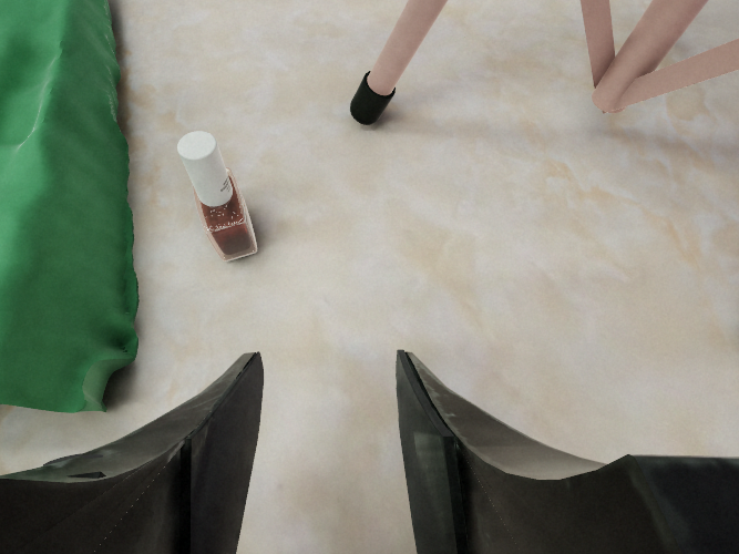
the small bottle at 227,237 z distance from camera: 20.5 centimetres
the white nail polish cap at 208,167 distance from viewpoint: 18.0 centimetres
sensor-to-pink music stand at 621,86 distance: 22.5 centimetres
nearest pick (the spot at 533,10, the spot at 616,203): the spot at 616,203
